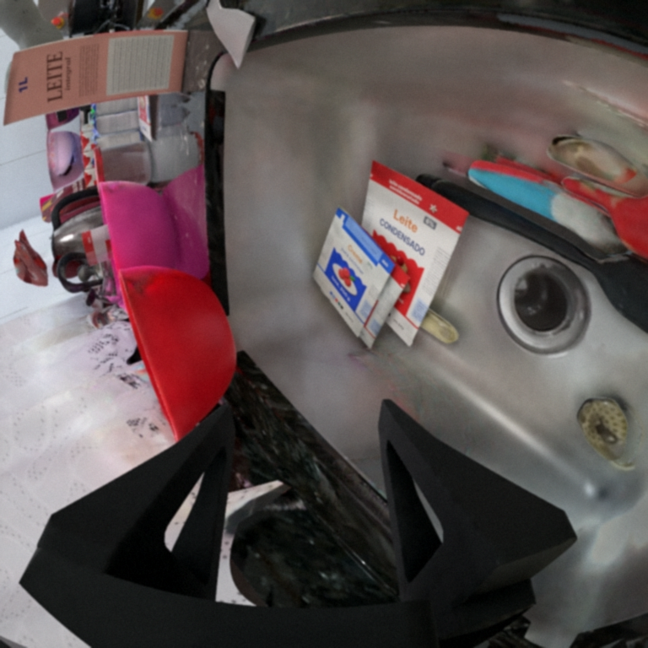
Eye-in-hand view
you're the gripper. is the empty red mixing bowl located at (x=164, y=324) less than 0.4 m from your fingertips? True or false?
True.
Looking at the wrist feed, should the fingers be moved up or down to point at the spot at (x=483, y=452)?
Down.
How much do I need to move up or down, in my own frame, to center the gripper on the red utensil located at (x=627, y=226) in m?
Up by 0.074 m.
How far is it from the fingertips to the black spatula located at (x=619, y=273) in m?
0.240 m.
Must the end effector translate rightward to align with the red utensil located at (x=627, y=226)? True or false?
True.
